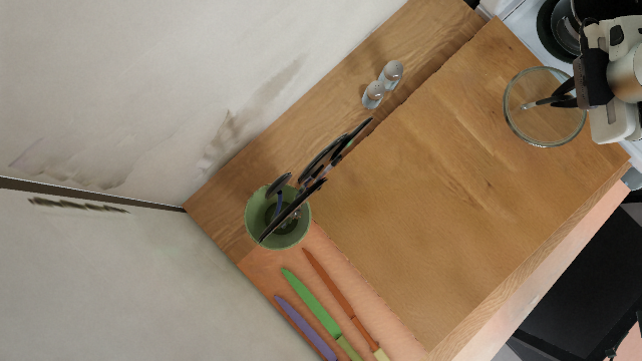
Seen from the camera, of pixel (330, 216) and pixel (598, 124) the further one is pixel (330, 216).
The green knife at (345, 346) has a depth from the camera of 81.8 cm.
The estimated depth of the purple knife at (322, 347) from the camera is 82.4 cm.
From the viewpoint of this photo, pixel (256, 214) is 78.5 cm away.
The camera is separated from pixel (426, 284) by 82.9 cm.
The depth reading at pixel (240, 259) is 84.4 cm.
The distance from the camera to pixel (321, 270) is 84.3 cm.
